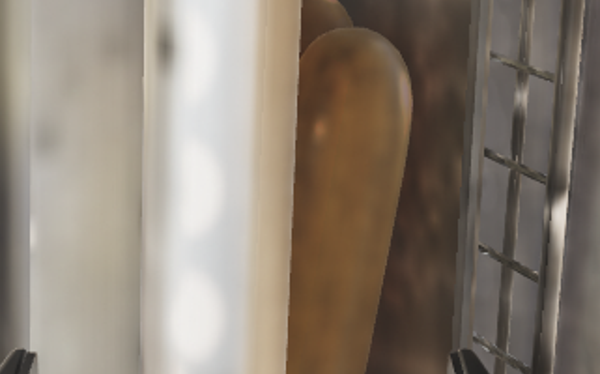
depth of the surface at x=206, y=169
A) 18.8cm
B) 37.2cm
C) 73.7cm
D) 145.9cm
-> A) 18.8cm
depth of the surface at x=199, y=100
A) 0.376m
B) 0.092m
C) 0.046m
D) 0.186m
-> D) 0.186m
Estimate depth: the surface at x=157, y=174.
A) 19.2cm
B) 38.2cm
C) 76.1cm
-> A) 19.2cm
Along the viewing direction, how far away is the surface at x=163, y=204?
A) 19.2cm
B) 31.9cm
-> A) 19.2cm
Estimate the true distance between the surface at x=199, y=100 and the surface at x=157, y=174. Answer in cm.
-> 1.2cm.
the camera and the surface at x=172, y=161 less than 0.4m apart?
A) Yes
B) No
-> A) Yes
